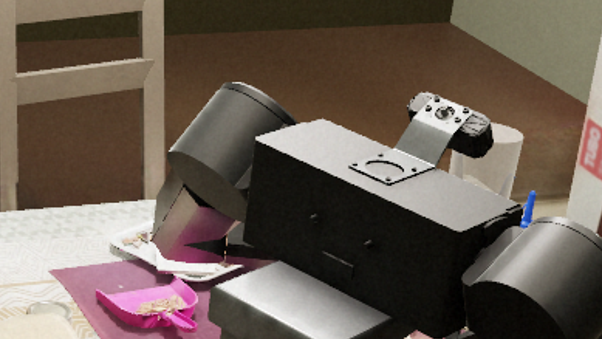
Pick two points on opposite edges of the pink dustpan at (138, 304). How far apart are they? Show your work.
Physical size ≈ 13.5 cm
Edges: (103, 304), (194, 304)
Size in pixels = 194 - 103 = 91 px
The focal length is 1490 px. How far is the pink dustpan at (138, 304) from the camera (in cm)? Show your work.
Distance from the camera = focal length * physical size / size in pixels = 1490 * 13.5 / 91 = 221.0 cm
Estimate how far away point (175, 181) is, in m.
1.773
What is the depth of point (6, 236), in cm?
233.9
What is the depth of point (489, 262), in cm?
140.3
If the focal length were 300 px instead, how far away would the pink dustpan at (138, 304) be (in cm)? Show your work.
Distance from the camera = focal length * physical size / size in pixels = 300 * 13.5 / 91 = 44.5 cm
